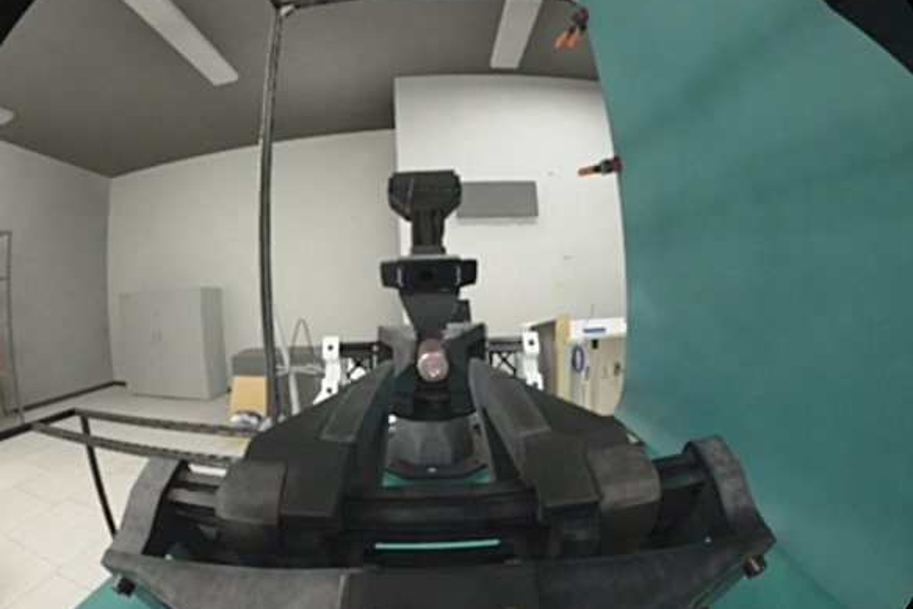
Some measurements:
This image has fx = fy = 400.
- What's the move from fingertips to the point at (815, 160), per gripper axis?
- 39.2 cm to the right, 11.7 cm up and 15.1 cm forward
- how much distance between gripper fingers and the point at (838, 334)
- 40.7 cm
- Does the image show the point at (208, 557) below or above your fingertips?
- Below
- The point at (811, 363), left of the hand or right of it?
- Right
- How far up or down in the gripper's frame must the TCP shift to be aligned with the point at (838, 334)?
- 3.3 cm down
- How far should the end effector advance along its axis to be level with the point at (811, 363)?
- 8.3 cm
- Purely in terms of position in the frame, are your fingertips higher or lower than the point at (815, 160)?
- Lower
